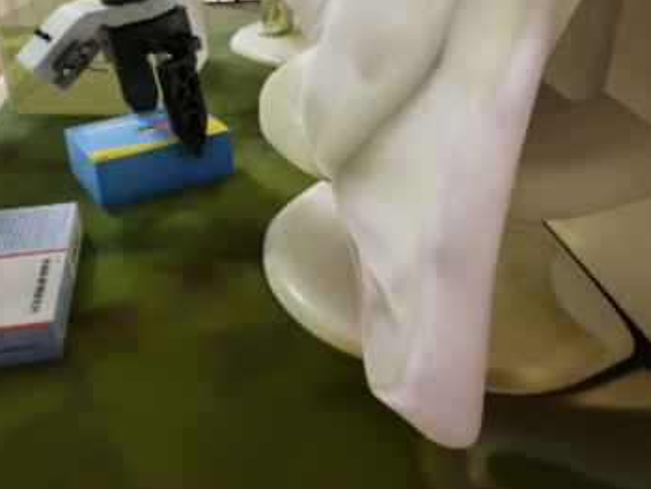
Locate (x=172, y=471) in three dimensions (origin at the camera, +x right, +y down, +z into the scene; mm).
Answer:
(-67, 97, 305)

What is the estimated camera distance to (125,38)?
1.568 feet

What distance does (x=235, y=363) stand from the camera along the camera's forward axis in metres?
0.365

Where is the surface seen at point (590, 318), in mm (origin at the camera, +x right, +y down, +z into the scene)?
(138, 38, 378)

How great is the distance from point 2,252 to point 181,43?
183 mm

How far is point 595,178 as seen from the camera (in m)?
0.295

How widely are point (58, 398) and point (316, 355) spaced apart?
13.0cm

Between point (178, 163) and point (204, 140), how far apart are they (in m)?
0.028

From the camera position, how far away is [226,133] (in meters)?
0.536

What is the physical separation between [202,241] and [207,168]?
0.308ft

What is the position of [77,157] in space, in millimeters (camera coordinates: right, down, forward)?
(-191, -67, 525)

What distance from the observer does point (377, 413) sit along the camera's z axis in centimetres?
33.6

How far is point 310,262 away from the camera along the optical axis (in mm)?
423

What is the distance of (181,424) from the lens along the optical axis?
328 mm

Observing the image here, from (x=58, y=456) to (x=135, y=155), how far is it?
0.248 m

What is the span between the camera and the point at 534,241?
0.443 metres

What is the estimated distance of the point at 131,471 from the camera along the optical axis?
1.000ft
